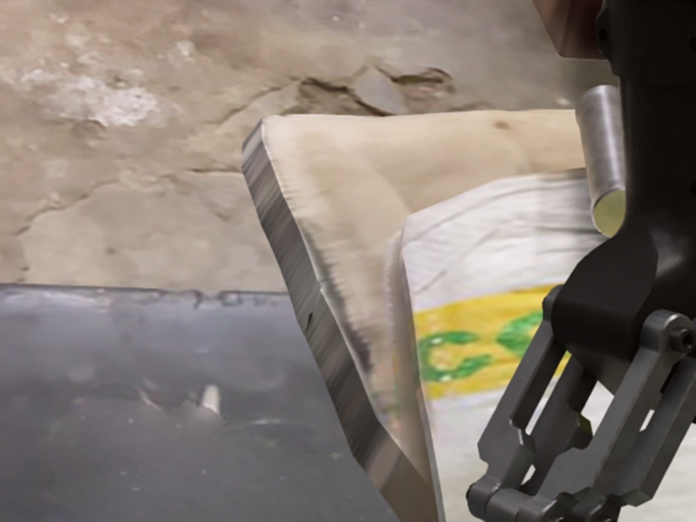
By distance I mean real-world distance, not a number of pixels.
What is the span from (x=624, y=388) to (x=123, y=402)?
675 millimetres

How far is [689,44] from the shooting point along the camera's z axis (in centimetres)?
38.2

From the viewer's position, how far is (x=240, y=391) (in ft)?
3.461

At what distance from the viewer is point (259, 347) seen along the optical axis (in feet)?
3.568

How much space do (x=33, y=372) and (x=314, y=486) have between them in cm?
17.0

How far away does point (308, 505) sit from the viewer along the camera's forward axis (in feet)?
3.250

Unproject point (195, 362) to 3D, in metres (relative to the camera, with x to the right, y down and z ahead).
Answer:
(-0.086, 0.057, 1.068)

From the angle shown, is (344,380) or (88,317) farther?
(88,317)

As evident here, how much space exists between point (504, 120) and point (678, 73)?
0.327 m

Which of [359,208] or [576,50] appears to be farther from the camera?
[576,50]

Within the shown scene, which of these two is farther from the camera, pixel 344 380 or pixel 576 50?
pixel 576 50

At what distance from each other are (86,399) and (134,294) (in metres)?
0.098

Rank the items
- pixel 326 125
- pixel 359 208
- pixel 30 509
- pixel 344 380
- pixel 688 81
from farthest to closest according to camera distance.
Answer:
pixel 30 509 > pixel 326 125 > pixel 359 208 > pixel 344 380 > pixel 688 81

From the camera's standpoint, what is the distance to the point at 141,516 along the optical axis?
3.169ft

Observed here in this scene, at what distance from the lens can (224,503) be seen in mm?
982

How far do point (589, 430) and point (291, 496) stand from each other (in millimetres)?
598

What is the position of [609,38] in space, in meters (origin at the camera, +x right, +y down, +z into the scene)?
(0.055, -0.047, 0.401)

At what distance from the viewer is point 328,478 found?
100.9cm

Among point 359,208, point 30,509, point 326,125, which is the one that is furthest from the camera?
point 30,509

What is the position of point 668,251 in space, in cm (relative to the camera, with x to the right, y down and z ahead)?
(6.6, -0.2, 39.2)

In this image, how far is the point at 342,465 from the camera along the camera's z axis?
101.9 centimetres

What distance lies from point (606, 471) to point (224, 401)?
2.227 feet

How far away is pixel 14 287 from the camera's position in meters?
1.097
